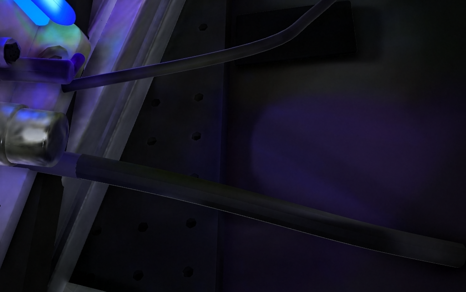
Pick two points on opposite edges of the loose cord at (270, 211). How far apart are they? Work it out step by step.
Actual size ≈ 1.1 cm
Edge pixels: (268, 223), (274, 197)
Size in the image = √((274 − 268)² + (223 − 197)²) = 27 px
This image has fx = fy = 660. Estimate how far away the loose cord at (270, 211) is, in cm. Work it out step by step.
Distance = focal length × actual size / size in the image = 660 × 1.1 / 27 = 26.9 cm
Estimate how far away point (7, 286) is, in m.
0.267
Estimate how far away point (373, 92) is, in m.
0.357
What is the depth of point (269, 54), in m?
0.383
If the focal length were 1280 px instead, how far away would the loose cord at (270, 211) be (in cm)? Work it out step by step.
Distance = focal length × actual size / size in the image = 1280 × 1.1 / 27 = 52.1 cm
